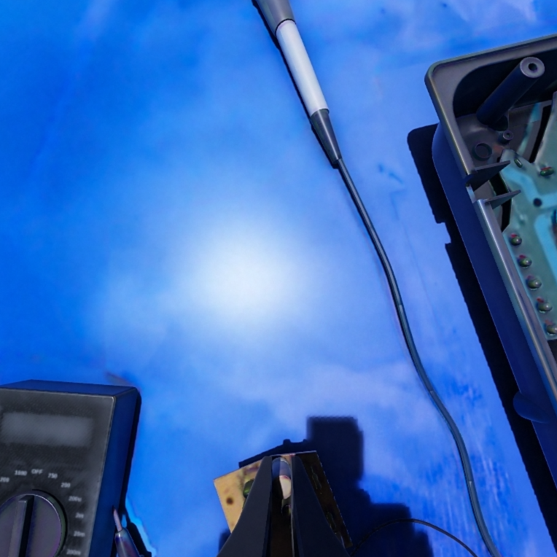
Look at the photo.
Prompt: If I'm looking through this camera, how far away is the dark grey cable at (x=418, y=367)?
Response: Maybe 16.8 cm.

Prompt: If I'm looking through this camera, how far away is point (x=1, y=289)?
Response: Maybe 18.4 cm.

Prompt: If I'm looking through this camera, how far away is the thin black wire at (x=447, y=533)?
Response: Maybe 15.6 cm.

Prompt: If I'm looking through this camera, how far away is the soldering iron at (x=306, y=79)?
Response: Maybe 19.0 cm.

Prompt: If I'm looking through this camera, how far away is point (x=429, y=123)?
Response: Maybe 19.9 cm.

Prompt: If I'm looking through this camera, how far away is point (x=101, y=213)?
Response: Maybe 19.1 cm.

